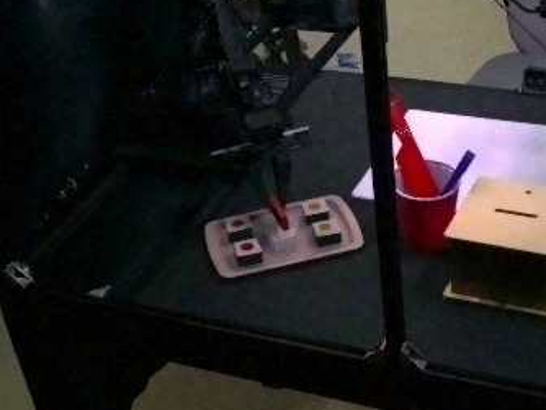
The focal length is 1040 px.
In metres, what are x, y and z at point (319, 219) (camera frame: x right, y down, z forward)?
(0.071, 0.022, 1.584)

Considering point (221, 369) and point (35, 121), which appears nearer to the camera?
point (221, 369)

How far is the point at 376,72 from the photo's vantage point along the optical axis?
1064 millimetres

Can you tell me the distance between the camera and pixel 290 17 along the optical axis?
2181 mm

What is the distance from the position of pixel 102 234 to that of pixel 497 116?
699 millimetres

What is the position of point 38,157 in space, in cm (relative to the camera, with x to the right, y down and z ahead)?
(-35.8, -7.2, 160.4)

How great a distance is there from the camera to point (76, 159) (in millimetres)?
1751

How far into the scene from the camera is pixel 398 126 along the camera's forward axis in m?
1.496

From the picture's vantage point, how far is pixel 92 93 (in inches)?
70.84

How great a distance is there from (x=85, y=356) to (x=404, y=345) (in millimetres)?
586

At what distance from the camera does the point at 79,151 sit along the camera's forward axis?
1763mm

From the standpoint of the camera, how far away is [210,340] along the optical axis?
1.406 metres

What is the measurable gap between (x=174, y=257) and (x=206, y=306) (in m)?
0.138

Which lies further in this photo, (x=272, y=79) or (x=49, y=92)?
(x=272, y=79)

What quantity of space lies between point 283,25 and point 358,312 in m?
0.906

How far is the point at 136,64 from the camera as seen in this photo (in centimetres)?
189.8

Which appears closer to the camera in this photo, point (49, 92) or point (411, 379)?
point (411, 379)
